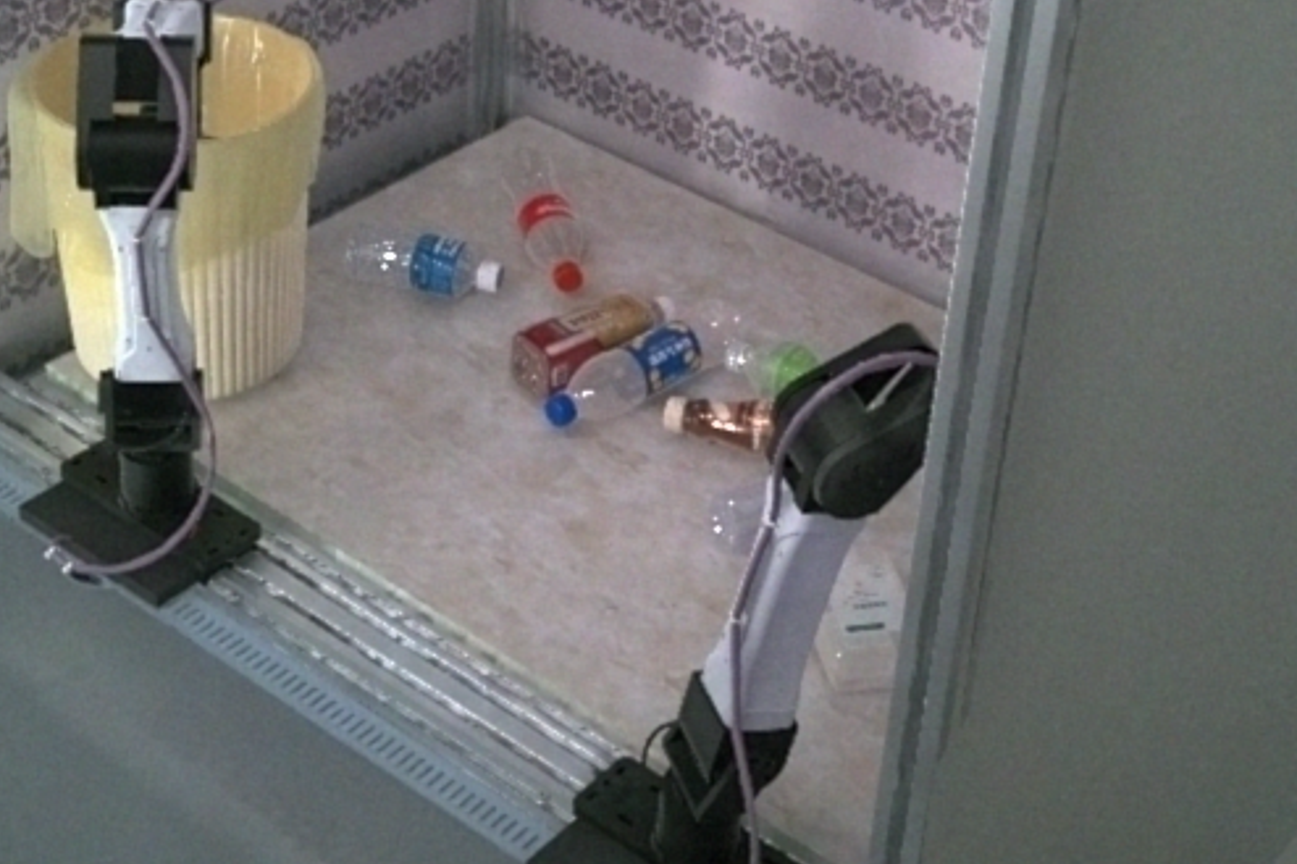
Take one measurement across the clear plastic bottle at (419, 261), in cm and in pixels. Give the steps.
Actual size: about 14.4 cm
Edge pixels: (346, 247), (482, 274)
Size in pixels = sqrt((482 - 346)^2 + (274 - 247)^2) = 139 px
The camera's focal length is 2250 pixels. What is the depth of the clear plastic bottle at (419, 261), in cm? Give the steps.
Distance from the camera = focal length * actual size / size in pixels = 2250 * 14.4 / 139 = 233.1 cm
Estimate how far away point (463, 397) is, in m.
2.198
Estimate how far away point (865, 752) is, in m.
1.827
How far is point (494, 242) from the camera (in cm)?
244.2
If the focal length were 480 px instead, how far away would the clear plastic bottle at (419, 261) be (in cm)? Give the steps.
Distance from the camera = focal length * actual size / size in pixels = 480 * 14.4 / 139 = 49.7 cm
